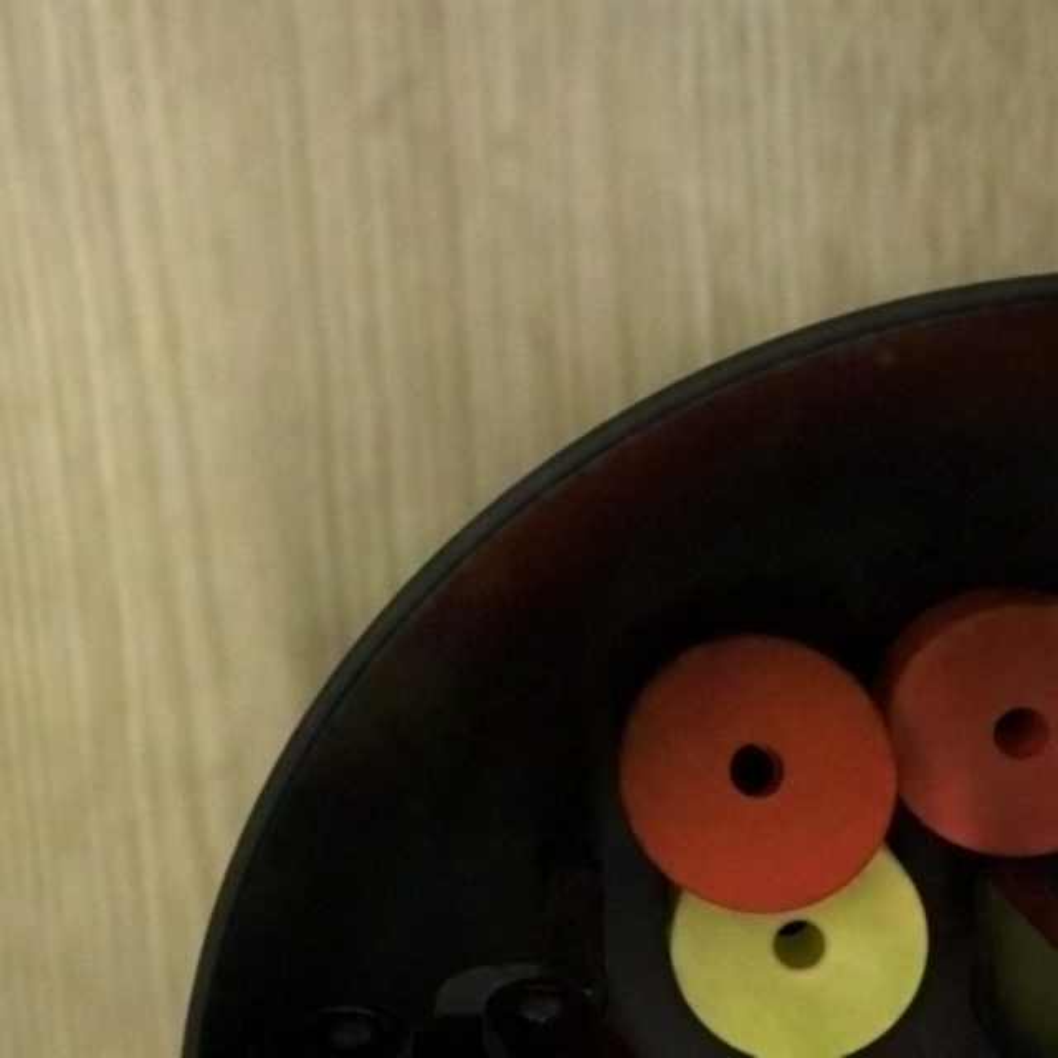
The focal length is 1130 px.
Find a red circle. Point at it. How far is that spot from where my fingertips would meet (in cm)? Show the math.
Where the fingertips would meet: pixel (779, 921), depth ≈ 16.1 cm
Red circle: pixel (837, 774), depth ≈ 14.6 cm
Ahead = object depth − fingertip depth = 14.6 − 16.1 = -1.5 cm
Right of the fingertips ≈ 0.4 cm
Down from the fingertips ≈ -2.4 cm
Distance = √(ahead² + right² + down²) = √((-1.5)² + 0.4² + (-2.4)²) = 2.9 cm
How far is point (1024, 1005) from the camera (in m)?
0.140
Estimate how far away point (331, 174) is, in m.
0.161
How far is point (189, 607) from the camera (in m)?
0.169
